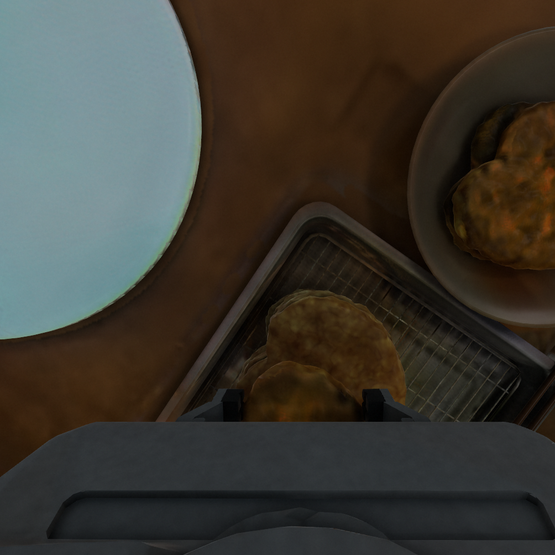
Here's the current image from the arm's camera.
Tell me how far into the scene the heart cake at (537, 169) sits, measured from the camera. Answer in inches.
8.1 in.
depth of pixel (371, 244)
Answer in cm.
24.8 cm.
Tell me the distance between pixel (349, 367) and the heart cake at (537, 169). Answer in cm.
20.0 cm.
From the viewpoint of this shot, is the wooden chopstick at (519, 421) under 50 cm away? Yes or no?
Yes.
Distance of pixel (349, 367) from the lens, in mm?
219 mm.
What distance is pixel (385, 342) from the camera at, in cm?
21.6 cm.
